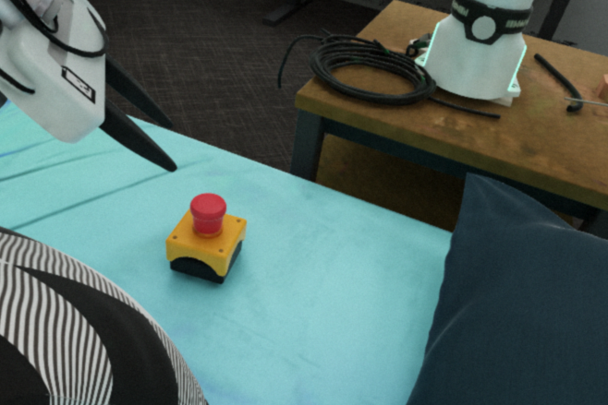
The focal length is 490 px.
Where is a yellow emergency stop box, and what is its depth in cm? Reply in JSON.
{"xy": [212, 237], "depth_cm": 57.4}
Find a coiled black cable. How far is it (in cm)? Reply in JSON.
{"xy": [426, 86], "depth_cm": 82.5}
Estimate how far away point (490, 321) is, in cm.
44.5
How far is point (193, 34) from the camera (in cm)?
228.7
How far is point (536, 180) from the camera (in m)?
0.686
